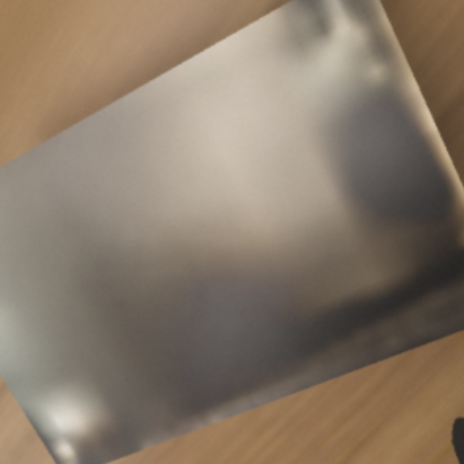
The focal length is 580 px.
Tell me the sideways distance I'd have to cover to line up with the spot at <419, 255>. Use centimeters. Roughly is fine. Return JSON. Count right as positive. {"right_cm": 6}
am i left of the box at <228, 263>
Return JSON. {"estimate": true}
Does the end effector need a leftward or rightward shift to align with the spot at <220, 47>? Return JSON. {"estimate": "right"}
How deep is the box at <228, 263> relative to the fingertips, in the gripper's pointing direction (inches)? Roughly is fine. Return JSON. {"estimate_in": 2}
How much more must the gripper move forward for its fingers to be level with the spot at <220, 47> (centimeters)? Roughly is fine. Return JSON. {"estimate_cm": 6}
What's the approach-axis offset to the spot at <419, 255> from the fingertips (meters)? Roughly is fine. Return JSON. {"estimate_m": 0.04}
